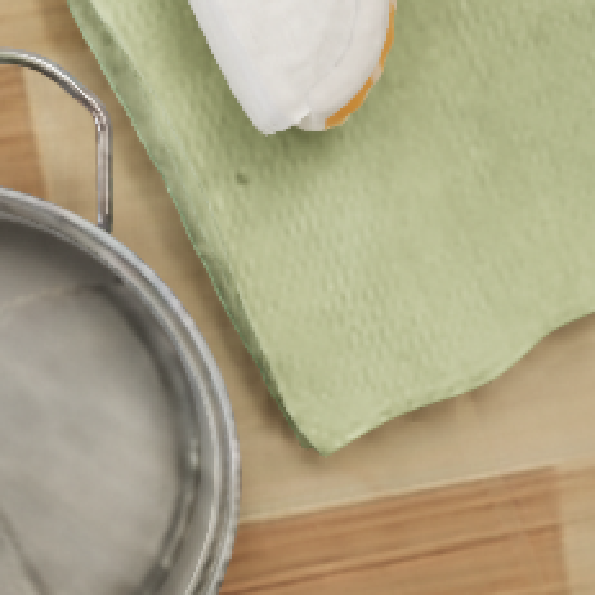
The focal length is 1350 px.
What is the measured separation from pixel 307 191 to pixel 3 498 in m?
0.08

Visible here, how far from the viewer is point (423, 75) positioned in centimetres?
24.3

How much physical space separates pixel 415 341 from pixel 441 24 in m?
0.06

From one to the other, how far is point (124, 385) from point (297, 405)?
0.03 m

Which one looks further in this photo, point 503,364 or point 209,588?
point 503,364

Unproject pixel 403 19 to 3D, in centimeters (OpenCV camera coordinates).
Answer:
(1.8, -4.8, 24.2)

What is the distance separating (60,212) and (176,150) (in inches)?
1.31

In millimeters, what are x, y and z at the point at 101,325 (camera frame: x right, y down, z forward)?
(-35, 5, 244)

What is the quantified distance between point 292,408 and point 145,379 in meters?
0.03

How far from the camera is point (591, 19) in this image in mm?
246

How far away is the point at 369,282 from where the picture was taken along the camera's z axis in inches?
9.60

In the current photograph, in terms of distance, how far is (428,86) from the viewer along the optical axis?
9.57 inches

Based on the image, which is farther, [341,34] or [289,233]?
[289,233]

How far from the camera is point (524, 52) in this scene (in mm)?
245

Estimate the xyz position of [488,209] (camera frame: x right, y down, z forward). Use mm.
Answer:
(34, -16, 246)

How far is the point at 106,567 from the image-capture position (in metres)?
0.25

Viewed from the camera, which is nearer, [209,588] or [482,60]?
[209,588]

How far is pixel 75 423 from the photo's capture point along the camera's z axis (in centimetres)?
24.5

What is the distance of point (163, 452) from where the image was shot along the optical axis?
24.7 centimetres

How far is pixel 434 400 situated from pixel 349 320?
0.02 m

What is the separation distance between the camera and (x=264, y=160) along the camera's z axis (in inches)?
9.46
